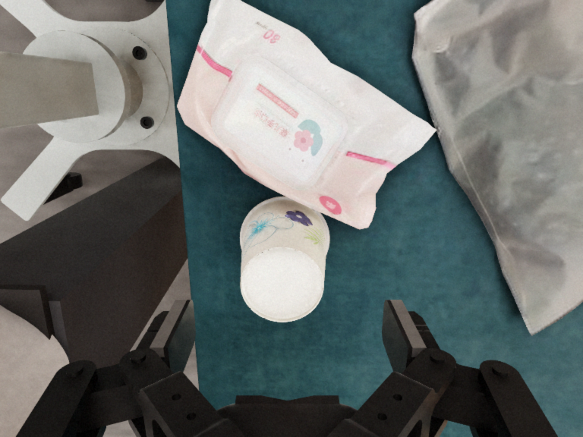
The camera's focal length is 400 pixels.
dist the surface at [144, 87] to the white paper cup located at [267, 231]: 24.9 inches
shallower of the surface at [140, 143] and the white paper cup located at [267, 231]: the white paper cup located at [267, 231]
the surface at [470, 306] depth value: 13.6 inches
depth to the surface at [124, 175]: 41.1 inches
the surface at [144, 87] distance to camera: 30.6 inches
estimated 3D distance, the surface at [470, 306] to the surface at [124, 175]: 36.9 inches
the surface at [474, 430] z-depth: 5.2 inches
